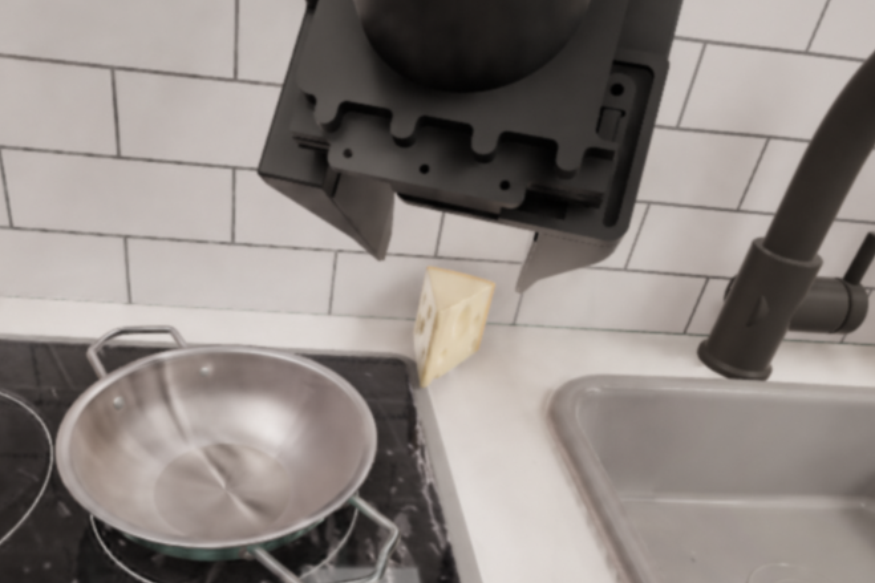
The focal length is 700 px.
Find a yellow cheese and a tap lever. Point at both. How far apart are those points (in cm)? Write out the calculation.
Yellow cheese: at (441, 299), depth ≈ 29.8 cm
Tap lever: at (867, 258), depth ≈ 33.7 cm
Difference across the image ≈ 21.1 cm
Depth difference = 33.7 - 29.8 = 3.9 cm
Total distance = √(difference across the image² + depth difference²) = √(21.1² + 3.9²) = 21.5 cm
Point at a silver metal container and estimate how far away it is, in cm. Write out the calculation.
Location: (205, 480)
Edge pixels: (71, 405), (355, 492)
Span in pixels = √((355 - 71)² + (492 - 405)²) = 297 px
Real span ≈ 9.7 cm
Depth = focal length · real span / span in pixels = 700 · 9.7 / 297 = 22.9 cm
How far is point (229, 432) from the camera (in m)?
0.26
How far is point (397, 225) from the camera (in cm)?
33.5
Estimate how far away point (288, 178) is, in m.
0.20
